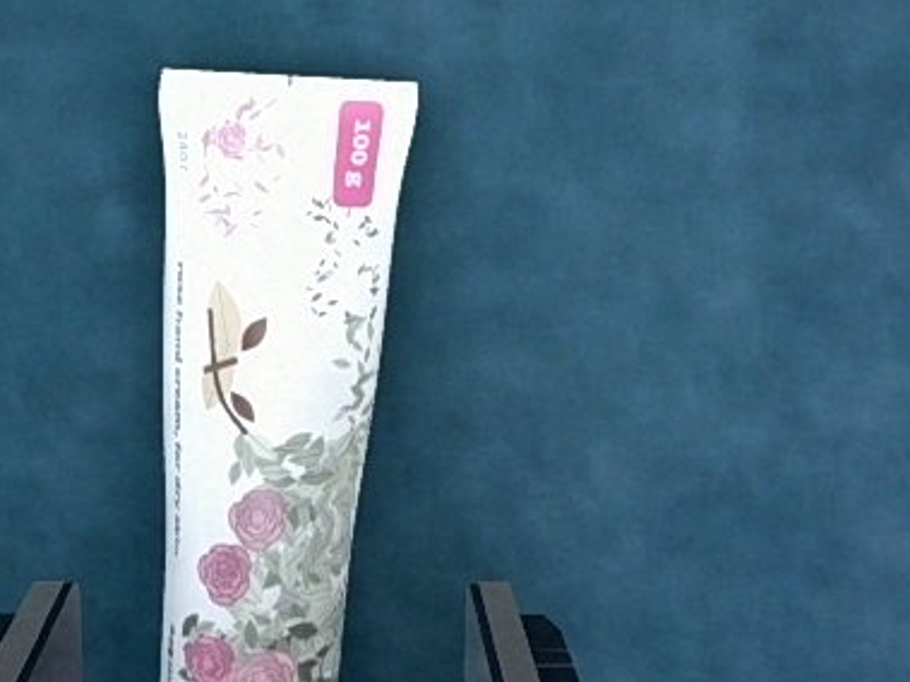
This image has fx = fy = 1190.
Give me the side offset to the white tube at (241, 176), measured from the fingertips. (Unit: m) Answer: left: 0.009 meters
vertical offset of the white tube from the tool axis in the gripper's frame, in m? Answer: up: 0.069 meters
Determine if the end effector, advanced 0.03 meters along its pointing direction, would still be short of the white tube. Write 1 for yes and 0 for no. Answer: 1
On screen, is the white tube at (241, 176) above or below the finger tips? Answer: above
